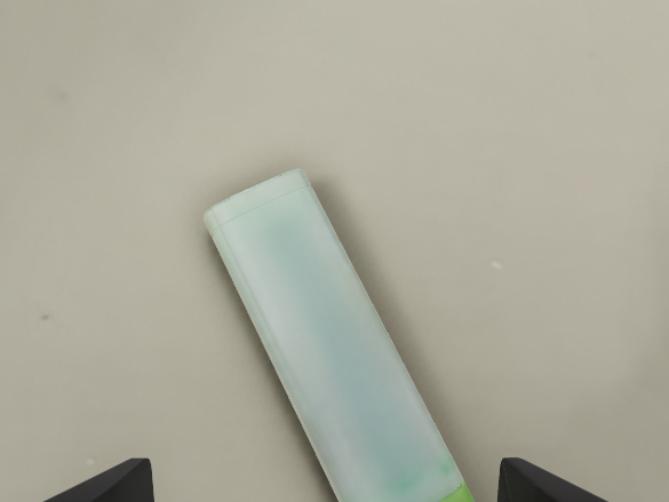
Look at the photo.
Could you tell me how far apart pixel <120, 275> and pixel <579, 280> really are? No need to be exact. Say it as you would aloud.
Five inches
From this vantage point, how far off is pixel <379, 96>? No need to be exact. Say it as you would aloud.
Seven inches
distance camera pixel <604, 408>
No need to be exact. Say it as you would aloud.
Seven inches
